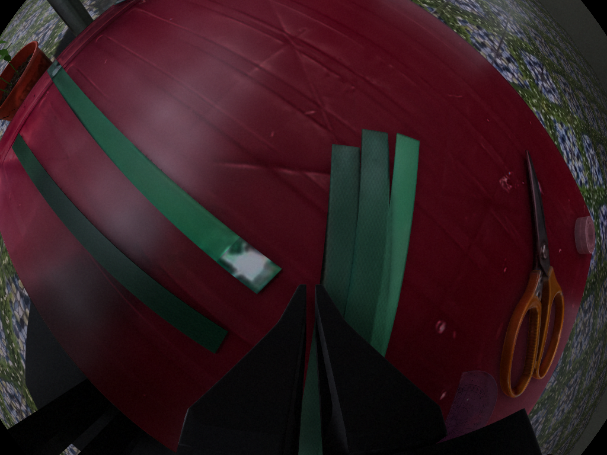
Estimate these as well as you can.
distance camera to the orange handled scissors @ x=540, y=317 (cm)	12.4
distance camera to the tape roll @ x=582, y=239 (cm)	14.0
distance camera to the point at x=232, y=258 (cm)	11.7
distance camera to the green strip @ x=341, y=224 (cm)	12.4
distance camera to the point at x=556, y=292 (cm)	12.8
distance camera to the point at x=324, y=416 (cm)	7.2
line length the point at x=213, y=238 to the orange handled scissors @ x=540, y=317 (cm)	24.4
